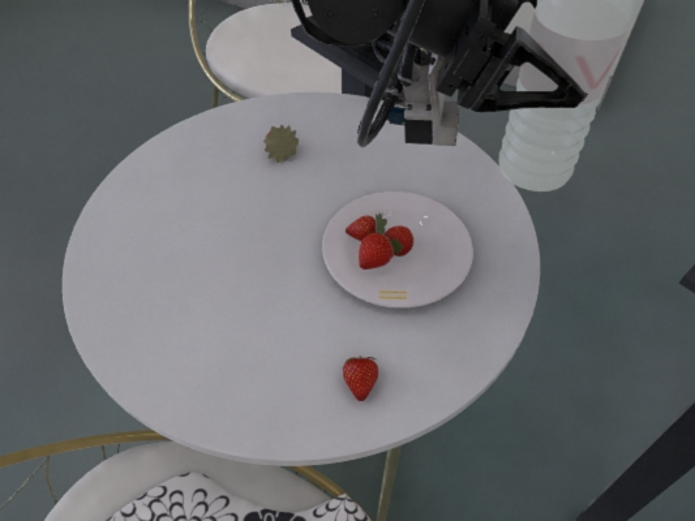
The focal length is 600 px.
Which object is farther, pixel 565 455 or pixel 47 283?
pixel 47 283

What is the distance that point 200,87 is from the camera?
77.27 inches

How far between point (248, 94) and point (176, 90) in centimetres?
90.3

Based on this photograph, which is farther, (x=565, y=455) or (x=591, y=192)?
(x=591, y=192)

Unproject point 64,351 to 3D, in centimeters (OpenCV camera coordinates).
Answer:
(-63.4, 20.3, 135.0)

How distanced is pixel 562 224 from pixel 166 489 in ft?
4.11

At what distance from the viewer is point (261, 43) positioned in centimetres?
122.9

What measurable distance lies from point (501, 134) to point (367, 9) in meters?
1.55

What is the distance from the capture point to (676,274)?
1.49 m

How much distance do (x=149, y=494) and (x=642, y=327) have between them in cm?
116.3

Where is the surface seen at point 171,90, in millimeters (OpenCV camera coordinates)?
(-571, -552, 1953)

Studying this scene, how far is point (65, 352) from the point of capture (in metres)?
1.35

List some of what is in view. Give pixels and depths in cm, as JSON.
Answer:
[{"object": "red strawberry", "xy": [279, 146], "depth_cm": 72.2}]

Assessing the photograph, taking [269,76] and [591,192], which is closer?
[269,76]

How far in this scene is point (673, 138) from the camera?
5.943ft

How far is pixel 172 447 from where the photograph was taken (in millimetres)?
715

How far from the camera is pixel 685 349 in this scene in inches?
53.43

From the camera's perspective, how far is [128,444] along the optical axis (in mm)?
1215
